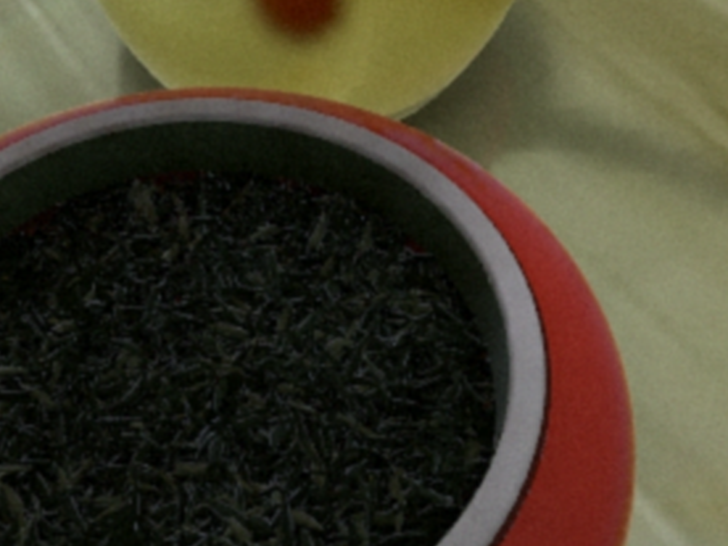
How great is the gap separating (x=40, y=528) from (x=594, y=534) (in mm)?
71

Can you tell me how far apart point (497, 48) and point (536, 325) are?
21.2 centimetres

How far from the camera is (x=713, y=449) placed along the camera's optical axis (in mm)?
236

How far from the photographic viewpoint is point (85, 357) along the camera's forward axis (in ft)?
0.489

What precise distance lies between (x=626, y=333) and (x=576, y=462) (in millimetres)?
139

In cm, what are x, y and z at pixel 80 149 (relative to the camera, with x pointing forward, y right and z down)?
(15.4, -4.5, -2.0)

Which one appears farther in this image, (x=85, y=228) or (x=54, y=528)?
(x=85, y=228)

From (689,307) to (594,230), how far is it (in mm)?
33

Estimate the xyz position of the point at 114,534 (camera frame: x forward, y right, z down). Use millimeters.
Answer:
(124, -32, 34)

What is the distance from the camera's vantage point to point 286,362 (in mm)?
140

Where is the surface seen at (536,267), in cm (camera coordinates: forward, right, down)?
(14.2, 2.4, -0.1)

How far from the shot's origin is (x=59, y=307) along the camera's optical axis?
0.149 m

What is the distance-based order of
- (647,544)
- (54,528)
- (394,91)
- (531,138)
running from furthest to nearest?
(531,138) → (394,91) → (647,544) → (54,528)

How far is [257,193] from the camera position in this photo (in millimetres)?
163

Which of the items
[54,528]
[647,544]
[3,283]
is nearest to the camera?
[54,528]

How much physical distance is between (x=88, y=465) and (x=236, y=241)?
42 millimetres

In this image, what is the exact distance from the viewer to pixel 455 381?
0.458 ft

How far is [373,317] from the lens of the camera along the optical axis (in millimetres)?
146

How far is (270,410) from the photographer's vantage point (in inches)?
5.29

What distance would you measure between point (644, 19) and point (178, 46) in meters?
0.160

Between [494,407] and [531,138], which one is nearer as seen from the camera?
[494,407]

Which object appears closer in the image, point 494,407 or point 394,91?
point 494,407

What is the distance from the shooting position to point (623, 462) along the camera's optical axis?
12.8cm
